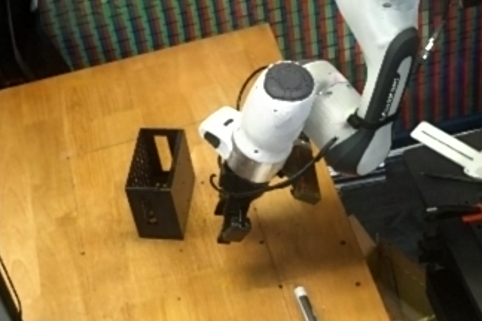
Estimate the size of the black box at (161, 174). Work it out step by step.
Real size ≈ 19.1 cm
Edge pixels: (150, 239), (170, 128)
Size in the image = √((170 - 150)² + (239 - 128)²) = 113 px
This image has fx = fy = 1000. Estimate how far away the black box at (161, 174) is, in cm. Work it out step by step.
Distance from the camera = focal length · real size / size in the image = 1000 · 19.1 / 113 = 169.0 cm
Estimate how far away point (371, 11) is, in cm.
126.1
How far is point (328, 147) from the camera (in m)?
1.361
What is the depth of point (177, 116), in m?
1.898
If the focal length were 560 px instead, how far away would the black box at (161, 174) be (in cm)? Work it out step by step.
Distance from the camera = focal length · real size / size in the image = 560 · 19.1 / 113 = 94.7 cm
